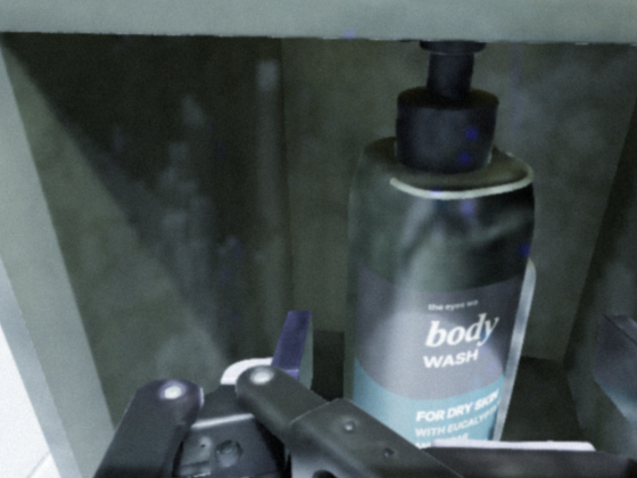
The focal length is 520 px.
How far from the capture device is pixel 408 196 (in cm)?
15.7

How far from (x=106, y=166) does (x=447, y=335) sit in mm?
118

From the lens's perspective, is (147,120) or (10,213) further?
(147,120)

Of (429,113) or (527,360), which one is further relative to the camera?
(527,360)

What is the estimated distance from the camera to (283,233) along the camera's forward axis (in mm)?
330

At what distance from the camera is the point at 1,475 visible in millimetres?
158

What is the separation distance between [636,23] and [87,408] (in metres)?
0.17

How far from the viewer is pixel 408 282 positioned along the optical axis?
0.545ft

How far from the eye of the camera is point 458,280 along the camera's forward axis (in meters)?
0.16

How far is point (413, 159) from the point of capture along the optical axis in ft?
0.55

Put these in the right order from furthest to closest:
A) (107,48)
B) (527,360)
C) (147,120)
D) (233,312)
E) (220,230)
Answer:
(527,360) → (233,312) → (220,230) → (147,120) → (107,48)

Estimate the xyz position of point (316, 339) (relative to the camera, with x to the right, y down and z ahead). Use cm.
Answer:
(-0.1, 7.1, 36.9)

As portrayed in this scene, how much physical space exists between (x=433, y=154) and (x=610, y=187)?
0.17 metres

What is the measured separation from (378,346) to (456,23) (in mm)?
126

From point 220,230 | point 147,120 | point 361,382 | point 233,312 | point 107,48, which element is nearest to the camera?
point 107,48

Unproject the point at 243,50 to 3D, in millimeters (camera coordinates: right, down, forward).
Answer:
(-33, -85, 235)

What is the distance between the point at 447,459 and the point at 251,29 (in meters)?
0.08

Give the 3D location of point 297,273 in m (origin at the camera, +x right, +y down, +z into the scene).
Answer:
(-0.014, 0.024, 0.359)

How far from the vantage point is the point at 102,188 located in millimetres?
144

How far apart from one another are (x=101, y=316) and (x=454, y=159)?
0.11 m

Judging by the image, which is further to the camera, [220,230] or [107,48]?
[220,230]

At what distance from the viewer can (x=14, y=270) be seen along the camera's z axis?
137mm

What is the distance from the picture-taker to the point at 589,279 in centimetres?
30.6
